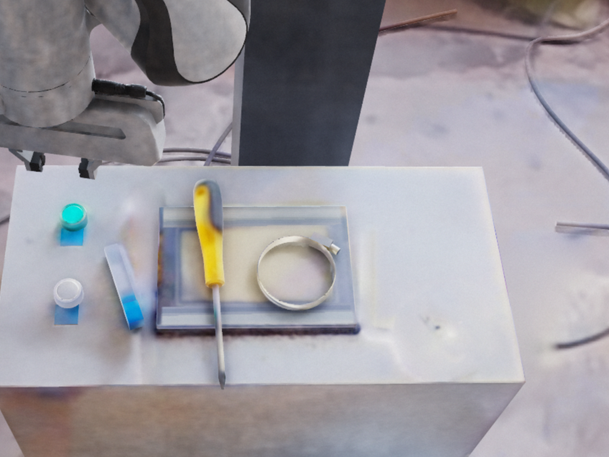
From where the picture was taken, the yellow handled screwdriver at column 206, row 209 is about 93.2 centimetres away.
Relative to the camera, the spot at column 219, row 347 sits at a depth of 87.5 centimetres.
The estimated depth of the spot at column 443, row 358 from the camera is 90.8 centimetres.
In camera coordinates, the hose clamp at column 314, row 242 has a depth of 94.1 centimetres.
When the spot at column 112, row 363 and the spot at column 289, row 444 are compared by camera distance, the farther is the spot at column 289, row 444.
